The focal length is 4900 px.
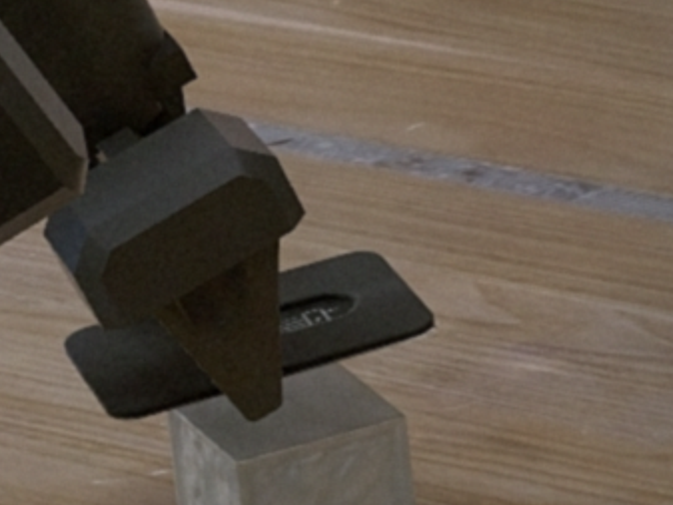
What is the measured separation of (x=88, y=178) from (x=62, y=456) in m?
0.241

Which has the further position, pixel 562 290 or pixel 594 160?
pixel 594 160

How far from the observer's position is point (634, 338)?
1566mm

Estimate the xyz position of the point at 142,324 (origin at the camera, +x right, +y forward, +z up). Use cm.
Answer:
(-5.6, 141.1, -2.1)

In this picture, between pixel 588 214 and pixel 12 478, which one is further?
pixel 588 214

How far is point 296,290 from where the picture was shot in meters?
1.414

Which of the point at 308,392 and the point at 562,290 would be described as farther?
the point at 562,290

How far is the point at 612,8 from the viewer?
185.8cm

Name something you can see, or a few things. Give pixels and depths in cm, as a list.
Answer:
- black keycard holder (332,298): 141.0 cm

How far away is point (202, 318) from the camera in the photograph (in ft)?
4.396

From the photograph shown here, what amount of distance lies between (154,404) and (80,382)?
21.9 centimetres

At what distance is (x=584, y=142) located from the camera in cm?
173.1

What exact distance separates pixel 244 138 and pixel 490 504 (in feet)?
0.700

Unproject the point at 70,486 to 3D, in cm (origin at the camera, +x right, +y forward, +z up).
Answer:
(-8.1, 150.3, -7.2)

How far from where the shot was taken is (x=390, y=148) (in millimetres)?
1744

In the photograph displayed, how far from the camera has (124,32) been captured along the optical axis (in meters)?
1.327

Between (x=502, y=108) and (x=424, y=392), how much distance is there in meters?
0.249

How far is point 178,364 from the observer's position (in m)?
1.382
